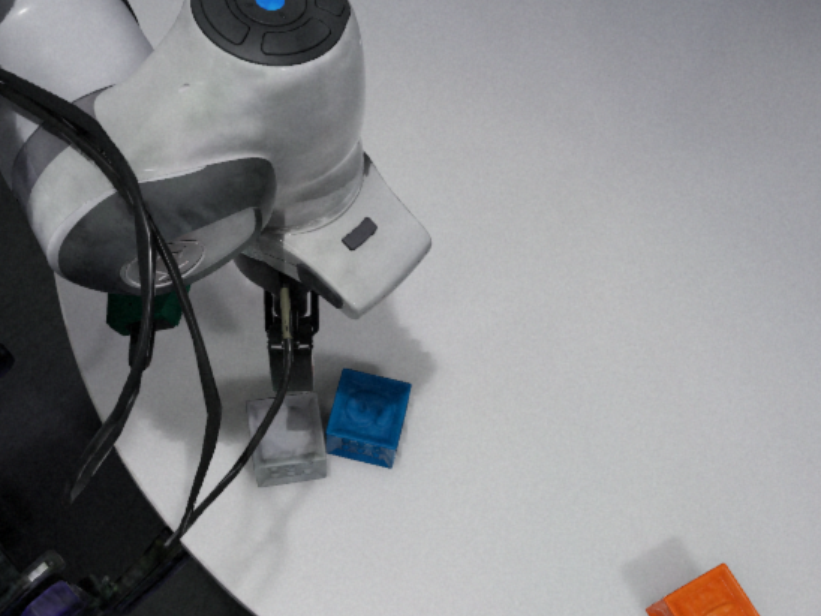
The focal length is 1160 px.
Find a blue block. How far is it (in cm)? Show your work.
Position in the image: (369, 402)
Edges: (331, 409), (402, 426)
Span in pixels = √((402 - 331)² + (426 - 409)²) = 73 px
Actual span ≈ 5.5 cm
Depth = focal length × actual span / span in pixels = 1160 × 5.5 / 73 = 87.4 cm
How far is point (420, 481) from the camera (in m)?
0.904
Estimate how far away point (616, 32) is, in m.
1.064
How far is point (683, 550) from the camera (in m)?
0.887
